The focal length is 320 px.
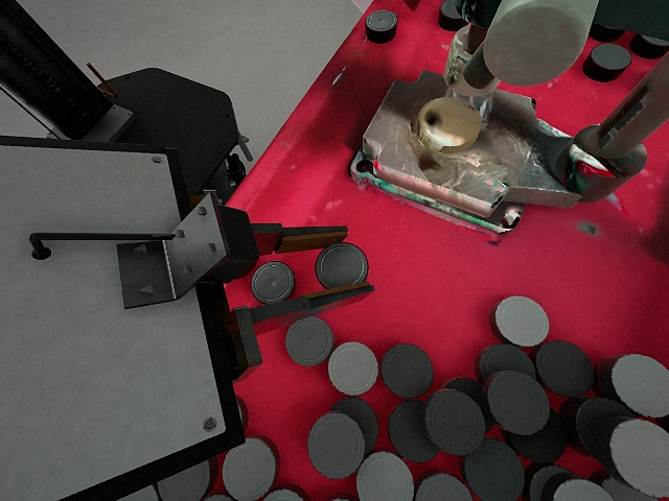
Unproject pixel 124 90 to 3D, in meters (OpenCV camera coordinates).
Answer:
(-0.624, -0.478, 0.954)

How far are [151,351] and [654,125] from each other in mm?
281

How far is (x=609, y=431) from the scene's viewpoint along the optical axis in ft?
0.558

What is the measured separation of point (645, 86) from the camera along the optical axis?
0.174 metres

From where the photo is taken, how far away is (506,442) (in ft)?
0.659

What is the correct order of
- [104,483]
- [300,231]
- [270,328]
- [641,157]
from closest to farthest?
[104,483], [270,328], [300,231], [641,157]

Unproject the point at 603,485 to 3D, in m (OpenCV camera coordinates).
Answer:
(0.153, 0.134, 0.182)

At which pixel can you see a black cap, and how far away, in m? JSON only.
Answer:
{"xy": [466, 429], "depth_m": 0.186}

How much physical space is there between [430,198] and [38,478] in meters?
0.259

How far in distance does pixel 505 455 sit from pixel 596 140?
0.209 metres

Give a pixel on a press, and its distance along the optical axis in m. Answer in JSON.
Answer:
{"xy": [428, 136], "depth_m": 0.249}

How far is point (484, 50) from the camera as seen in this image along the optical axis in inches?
4.34

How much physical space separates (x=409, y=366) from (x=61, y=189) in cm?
20.8

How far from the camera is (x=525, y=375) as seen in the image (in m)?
0.193

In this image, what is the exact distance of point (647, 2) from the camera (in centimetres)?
13.6

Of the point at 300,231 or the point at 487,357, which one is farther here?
the point at 487,357

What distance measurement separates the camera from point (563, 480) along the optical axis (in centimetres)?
17.5

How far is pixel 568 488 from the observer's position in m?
0.172

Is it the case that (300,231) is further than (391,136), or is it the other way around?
(391,136)
